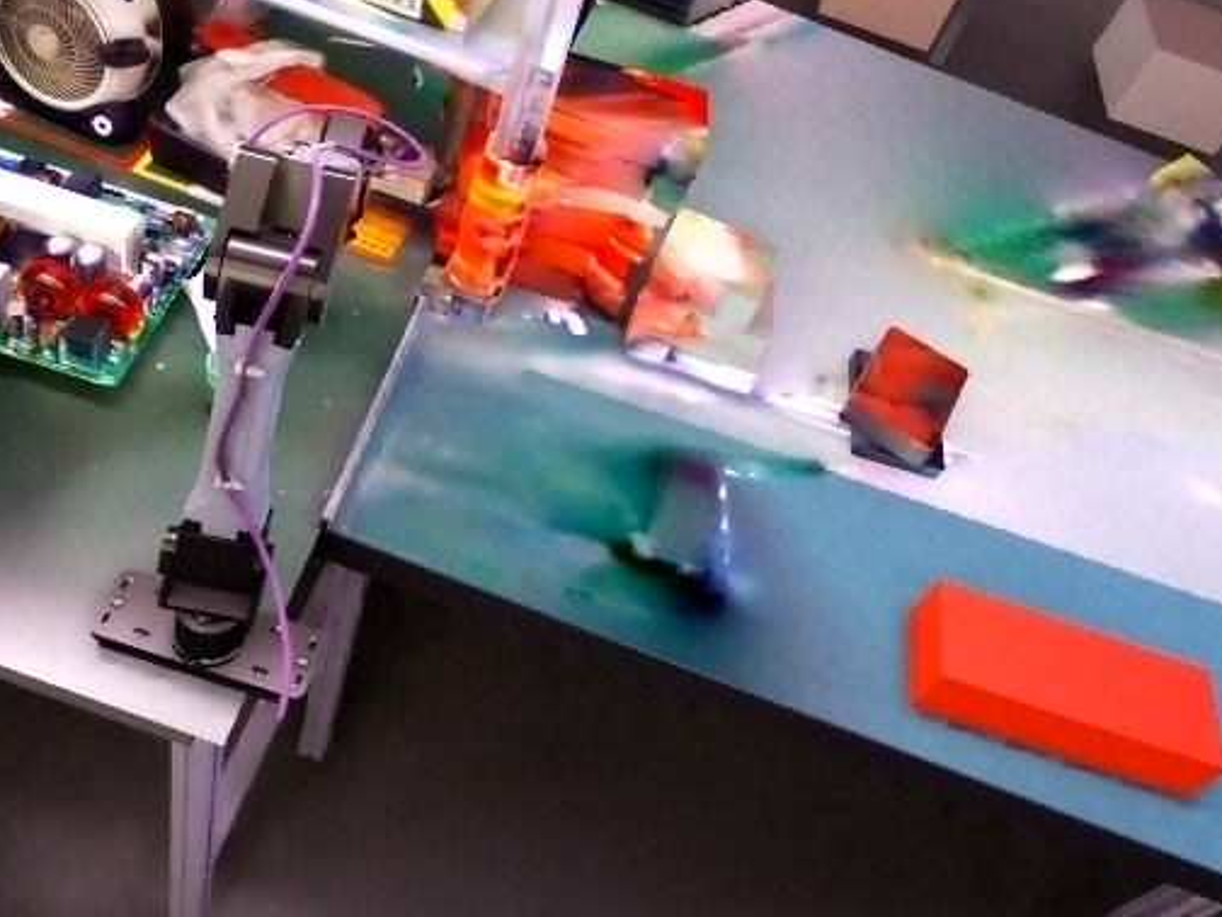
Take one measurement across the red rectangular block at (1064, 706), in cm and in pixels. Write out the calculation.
Actual size ~ 14.0 cm
Edges: (1050, 751), (1091, 629)
Apparent size = sqrt((1091 - 1050)**2 + (751 - 629)**2) = 129 px
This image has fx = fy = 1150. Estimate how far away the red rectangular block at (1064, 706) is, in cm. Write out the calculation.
Depth = focal length * actual size / apparent size = 1150 * 14.0 / 129 = 124.8 cm
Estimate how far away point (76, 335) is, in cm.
116.6
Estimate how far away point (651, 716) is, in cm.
194.5
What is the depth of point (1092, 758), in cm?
122.5
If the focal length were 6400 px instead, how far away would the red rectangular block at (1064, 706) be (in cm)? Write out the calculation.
Depth = focal length * actual size / apparent size = 6400 * 14.0 / 129 = 694.6 cm
